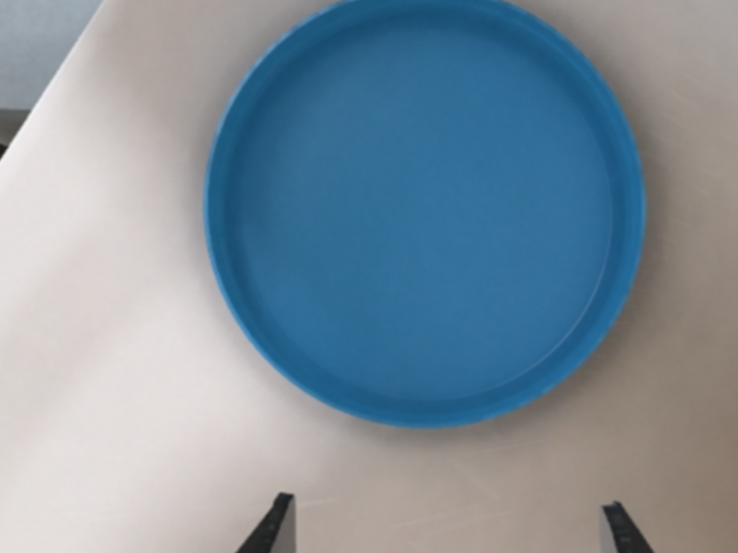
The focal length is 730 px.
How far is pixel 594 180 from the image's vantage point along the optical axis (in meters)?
0.231

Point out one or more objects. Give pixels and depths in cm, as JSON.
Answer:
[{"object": "blue container lid", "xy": [439, 174], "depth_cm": 23.5}]

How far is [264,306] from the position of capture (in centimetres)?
23.7

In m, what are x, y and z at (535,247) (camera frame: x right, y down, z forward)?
(0.054, -0.009, 0.231)

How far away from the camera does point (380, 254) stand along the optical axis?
0.771 ft

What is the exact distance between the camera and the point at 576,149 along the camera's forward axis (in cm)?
23.1

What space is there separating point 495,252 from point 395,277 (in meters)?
0.033

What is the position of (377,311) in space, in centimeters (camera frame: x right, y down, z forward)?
(0.3, 1.1, 23.5)

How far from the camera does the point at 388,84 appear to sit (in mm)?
237

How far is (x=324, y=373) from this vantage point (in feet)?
0.772

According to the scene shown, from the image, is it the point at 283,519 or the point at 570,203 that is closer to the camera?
the point at 283,519

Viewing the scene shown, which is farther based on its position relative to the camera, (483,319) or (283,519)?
(483,319)

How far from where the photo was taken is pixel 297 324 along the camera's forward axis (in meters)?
0.236

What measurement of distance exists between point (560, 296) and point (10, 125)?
1.271 ft

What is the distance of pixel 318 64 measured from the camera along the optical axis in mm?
238

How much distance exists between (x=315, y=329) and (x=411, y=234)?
0.141 feet

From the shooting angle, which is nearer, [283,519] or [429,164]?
[283,519]

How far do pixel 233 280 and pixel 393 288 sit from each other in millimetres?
49
